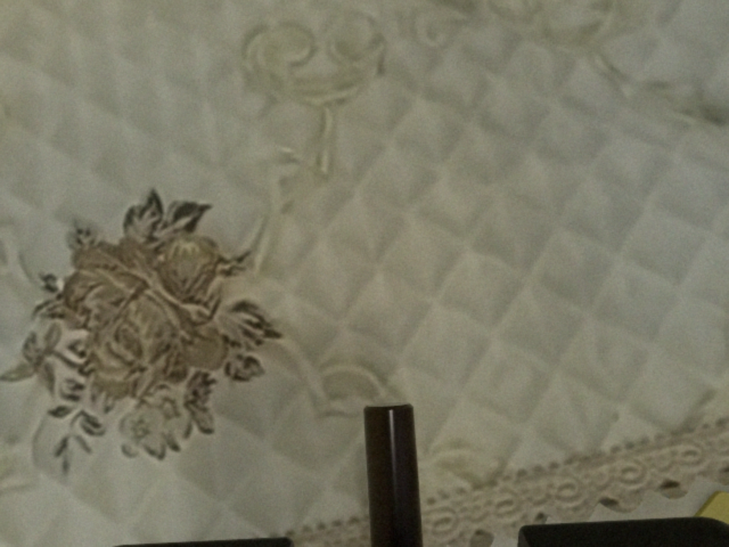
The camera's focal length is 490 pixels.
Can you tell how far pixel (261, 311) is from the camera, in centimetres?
22.4 centimetres
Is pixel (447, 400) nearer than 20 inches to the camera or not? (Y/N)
Y
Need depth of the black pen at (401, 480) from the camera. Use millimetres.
134 millimetres
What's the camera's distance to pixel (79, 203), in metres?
0.242 metres
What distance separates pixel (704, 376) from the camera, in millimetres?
209 millimetres
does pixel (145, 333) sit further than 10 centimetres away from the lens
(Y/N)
Y
